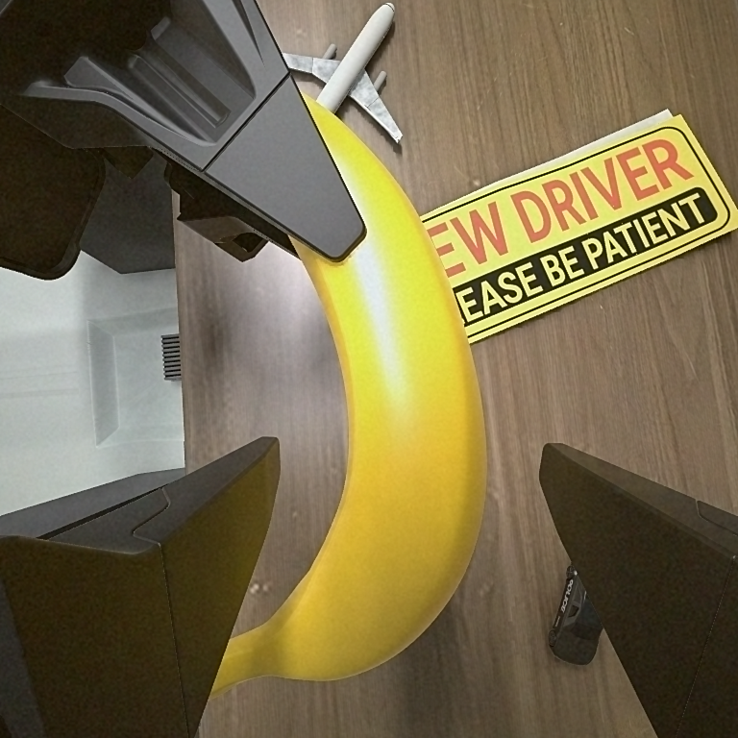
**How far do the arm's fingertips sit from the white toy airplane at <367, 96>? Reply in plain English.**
The gap from the gripper tips to the white toy airplane is around 12.5 inches.

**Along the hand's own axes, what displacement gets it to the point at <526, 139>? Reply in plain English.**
Using the gripper's own axes, the move from the fingertips to the point at <526, 139> is 4.3 inches to the right, 4.6 inches up and 11.4 inches forward.

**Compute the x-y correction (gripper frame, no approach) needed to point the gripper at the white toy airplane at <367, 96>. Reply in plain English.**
The alignment correction needed for the white toy airplane at <367, 96> in the end effector's frame is 0.5 inches to the left and 5.7 inches up.

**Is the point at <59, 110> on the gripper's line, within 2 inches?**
no

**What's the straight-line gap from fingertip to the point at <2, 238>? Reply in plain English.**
Straight-line range from the fingertips to the point at <2, 238>: 5.4 inches.

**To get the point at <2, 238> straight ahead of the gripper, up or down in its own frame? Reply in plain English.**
For pointing at the point at <2, 238>, the required vertical shift in the gripper's own frame is up.

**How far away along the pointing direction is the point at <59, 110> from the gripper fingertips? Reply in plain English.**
The forward offset of the point at <59, 110> from the gripper's fingertips along the approach axis is 0.3 inches.

